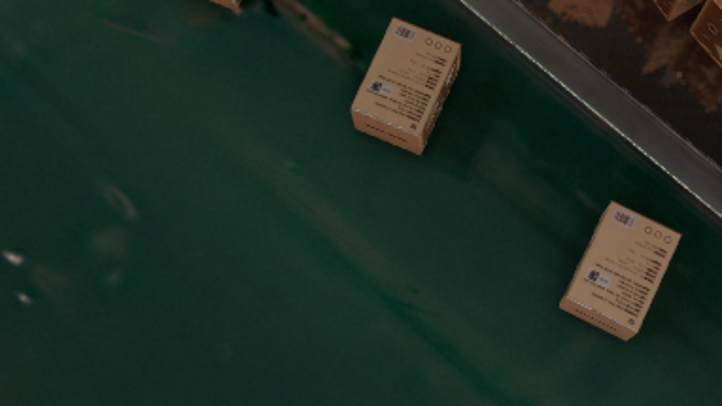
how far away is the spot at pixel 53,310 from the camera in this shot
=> 115.9 cm
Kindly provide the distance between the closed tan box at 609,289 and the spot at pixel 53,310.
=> 53.6 cm
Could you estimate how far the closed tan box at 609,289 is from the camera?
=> 105.5 cm
